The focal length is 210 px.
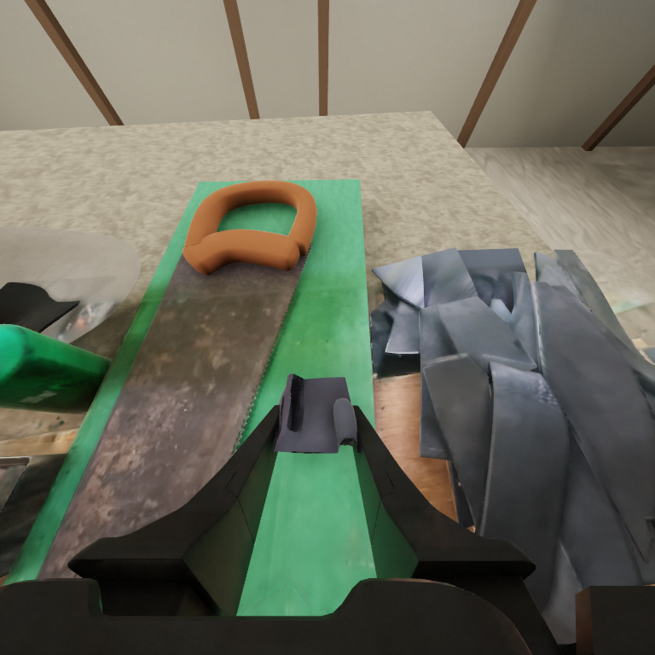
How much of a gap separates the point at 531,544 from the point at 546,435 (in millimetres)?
55

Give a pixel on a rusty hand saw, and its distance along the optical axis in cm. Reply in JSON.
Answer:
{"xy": [217, 290], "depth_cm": 21.8}

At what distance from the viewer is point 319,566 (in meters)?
0.131

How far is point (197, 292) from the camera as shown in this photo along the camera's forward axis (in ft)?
0.710

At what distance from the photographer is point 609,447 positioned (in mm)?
116

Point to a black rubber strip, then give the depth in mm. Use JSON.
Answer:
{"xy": [317, 406], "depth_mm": 118}

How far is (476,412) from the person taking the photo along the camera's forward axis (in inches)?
5.31

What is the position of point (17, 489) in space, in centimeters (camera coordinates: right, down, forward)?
(-18.9, 9.9, 13.1)

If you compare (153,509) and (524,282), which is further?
(524,282)

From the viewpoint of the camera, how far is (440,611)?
1.4 centimetres

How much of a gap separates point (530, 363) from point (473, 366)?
0.036 m

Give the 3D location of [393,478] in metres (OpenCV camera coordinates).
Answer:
(0.024, 0.056, 0.079)

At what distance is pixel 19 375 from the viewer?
13.8cm

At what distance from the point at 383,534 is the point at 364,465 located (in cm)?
2.2

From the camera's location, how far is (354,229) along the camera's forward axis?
26.9 cm

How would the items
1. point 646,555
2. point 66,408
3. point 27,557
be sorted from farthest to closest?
point 66,408 → point 27,557 → point 646,555

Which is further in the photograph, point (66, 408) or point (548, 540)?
point (66, 408)

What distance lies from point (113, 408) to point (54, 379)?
42 millimetres

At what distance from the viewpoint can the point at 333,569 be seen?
131mm
